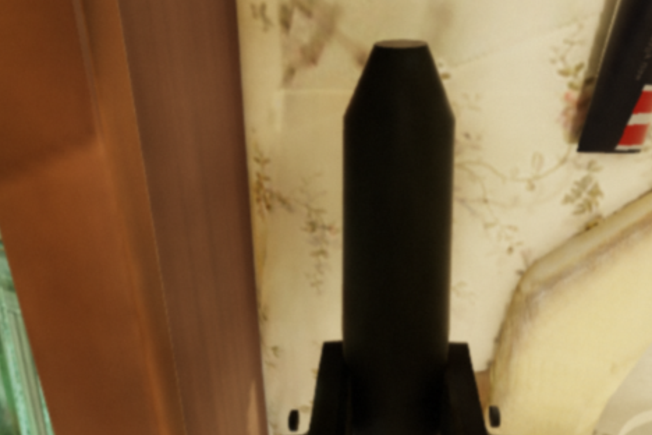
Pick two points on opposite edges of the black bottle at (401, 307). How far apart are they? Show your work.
Actual size ≈ 2.3 cm
Edges: (341, 307), (449, 308)
Size in the image = √((449 − 341)² + (308 − 307)²) = 108 px
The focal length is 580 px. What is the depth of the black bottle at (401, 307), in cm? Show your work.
Distance from the camera = focal length × actual size ÷ size in the image = 580 × 2.3 ÷ 108 = 12.4 cm
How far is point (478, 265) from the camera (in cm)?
34.3
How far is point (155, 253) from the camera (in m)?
0.252
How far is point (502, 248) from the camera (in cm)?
33.6
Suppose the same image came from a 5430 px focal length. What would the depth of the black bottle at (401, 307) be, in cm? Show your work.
Distance from the camera = focal length × actual size ÷ size in the image = 5430 × 2.3 ÷ 108 = 115.6 cm
